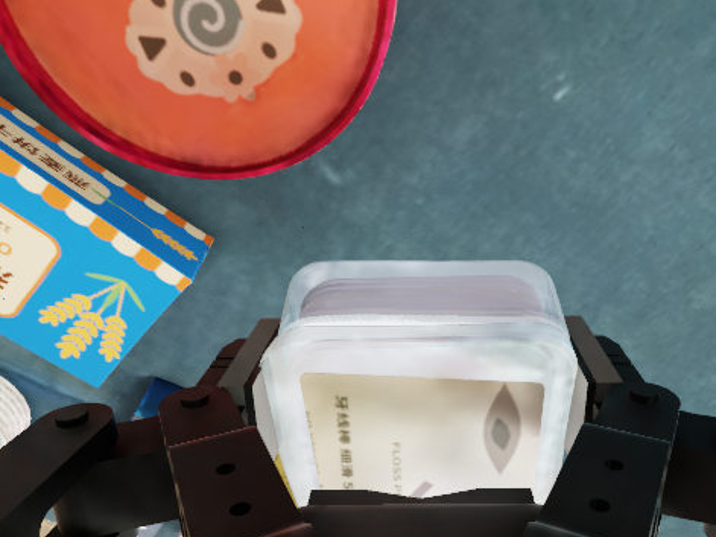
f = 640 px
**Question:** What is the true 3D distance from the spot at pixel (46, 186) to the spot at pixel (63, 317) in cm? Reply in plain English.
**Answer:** It's about 7.3cm.

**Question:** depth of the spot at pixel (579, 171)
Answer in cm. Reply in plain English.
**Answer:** Roughly 32.8cm.

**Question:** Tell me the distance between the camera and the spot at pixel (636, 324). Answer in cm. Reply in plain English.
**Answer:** The depth is 37.4cm.

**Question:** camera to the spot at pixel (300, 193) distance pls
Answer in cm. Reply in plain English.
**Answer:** 35.0cm from the camera.

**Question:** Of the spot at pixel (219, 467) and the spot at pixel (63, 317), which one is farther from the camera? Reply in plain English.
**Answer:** It would be the spot at pixel (63, 317).

